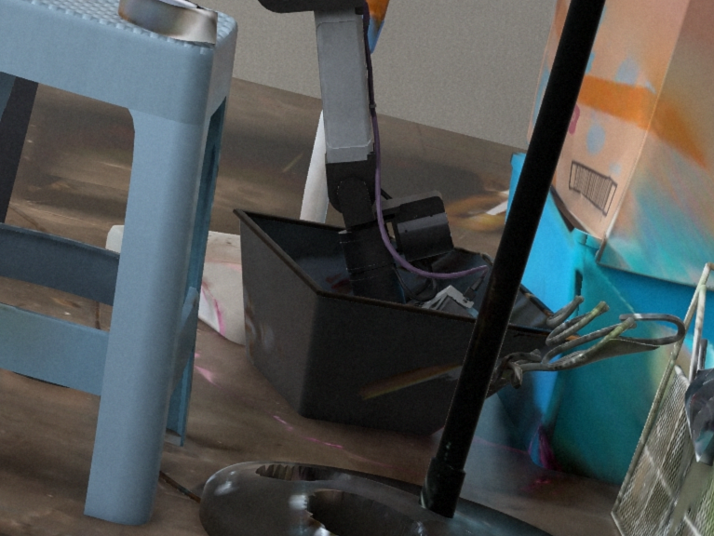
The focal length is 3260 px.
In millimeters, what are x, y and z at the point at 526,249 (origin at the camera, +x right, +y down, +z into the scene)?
(169, -18, 3257)

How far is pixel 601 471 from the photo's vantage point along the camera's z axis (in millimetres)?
3851

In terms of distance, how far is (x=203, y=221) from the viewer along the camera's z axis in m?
3.50

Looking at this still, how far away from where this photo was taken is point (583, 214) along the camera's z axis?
3845 mm

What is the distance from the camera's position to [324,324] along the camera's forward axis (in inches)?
143.35

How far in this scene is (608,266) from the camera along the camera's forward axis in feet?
12.32

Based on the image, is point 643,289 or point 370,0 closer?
point 643,289

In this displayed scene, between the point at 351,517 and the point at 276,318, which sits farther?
the point at 276,318

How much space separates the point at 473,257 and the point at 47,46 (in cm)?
94.5

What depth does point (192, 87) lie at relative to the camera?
10.466 feet

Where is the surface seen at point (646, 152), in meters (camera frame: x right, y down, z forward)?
(0.330, -0.132, 3.719)

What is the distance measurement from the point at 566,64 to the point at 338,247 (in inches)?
30.40

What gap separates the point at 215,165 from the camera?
3435mm

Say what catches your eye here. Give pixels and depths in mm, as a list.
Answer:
- blue plastic stool (81, 36): 3185 mm

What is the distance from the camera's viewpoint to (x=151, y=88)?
10.460 feet

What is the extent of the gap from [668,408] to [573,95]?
575 mm

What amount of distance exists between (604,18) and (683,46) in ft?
0.65

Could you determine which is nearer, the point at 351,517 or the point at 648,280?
the point at 351,517
